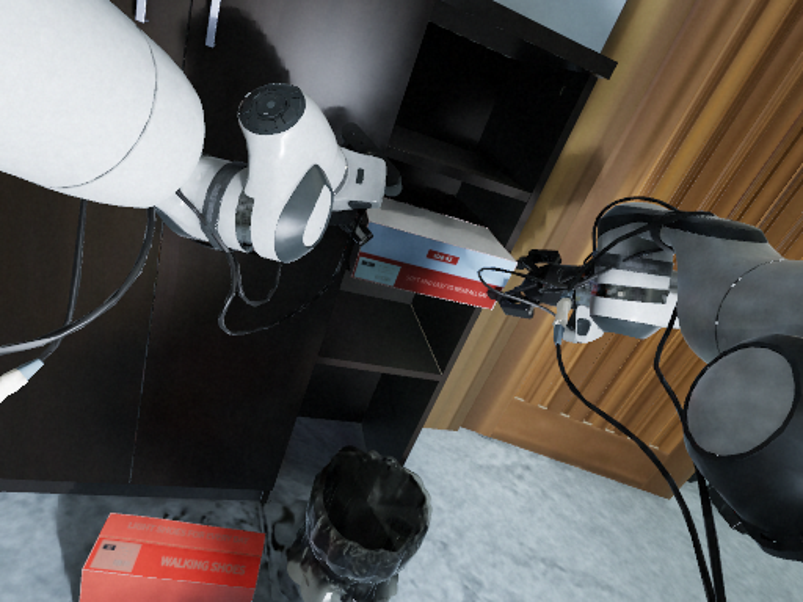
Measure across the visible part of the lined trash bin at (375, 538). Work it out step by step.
Physical size ~ 24.1 cm
Edges: (305, 513), (416, 553)
Size in pixels = sqrt((416 - 305)**2 + (553 - 513)**2) = 118 px
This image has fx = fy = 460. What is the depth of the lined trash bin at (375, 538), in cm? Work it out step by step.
Distance from the camera = focal length * physical size / size in pixels = 460 * 24.1 / 118 = 93.9 cm
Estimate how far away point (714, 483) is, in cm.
26.2
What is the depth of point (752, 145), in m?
1.219
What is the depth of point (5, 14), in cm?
18.3
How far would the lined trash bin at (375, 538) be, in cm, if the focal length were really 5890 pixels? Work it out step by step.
Distance from the camera = focal length * physical size / size in pixels = 5890 * 24.1 / 118 = 1203.0 cm
